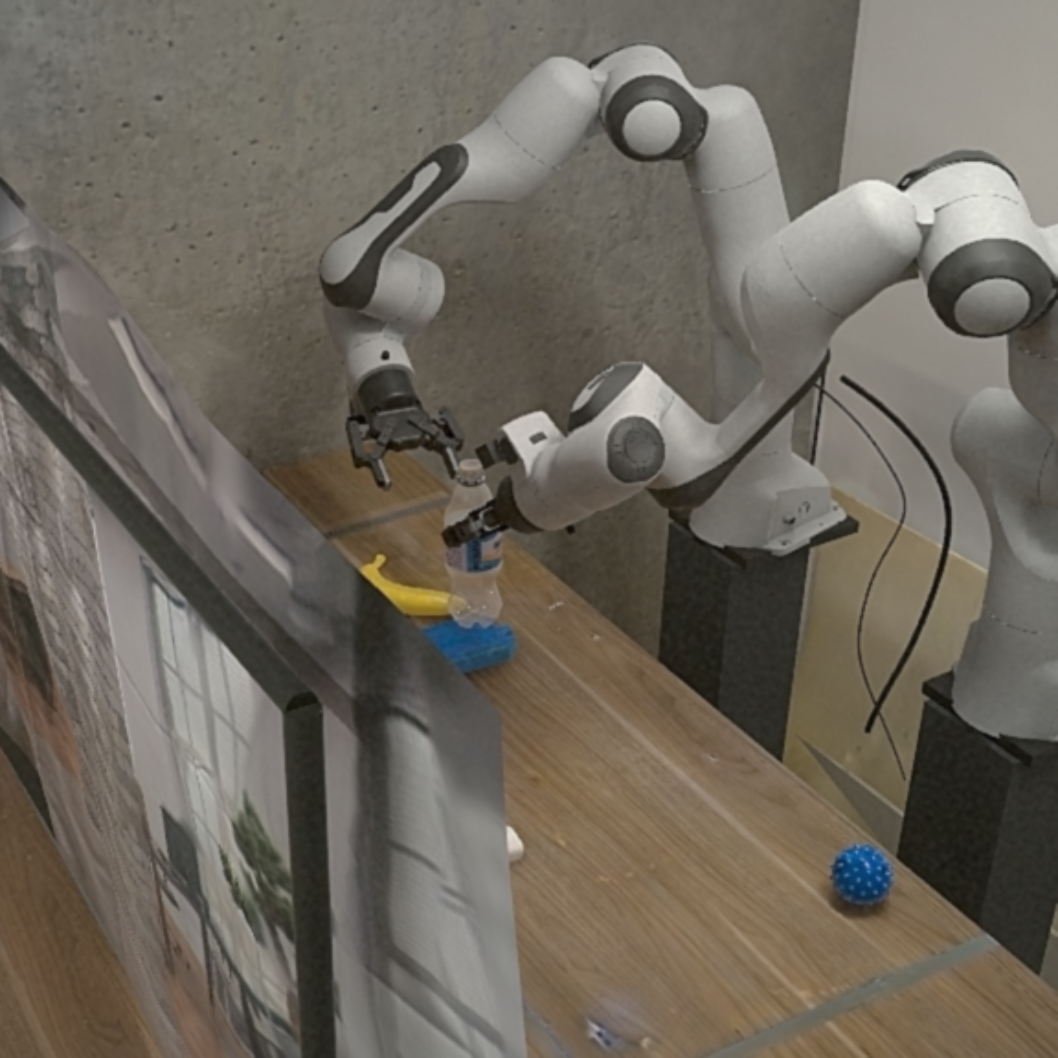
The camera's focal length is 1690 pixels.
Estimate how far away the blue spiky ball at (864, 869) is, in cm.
171.9
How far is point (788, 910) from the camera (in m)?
1.734
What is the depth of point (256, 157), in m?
2.360
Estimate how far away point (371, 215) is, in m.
2.149
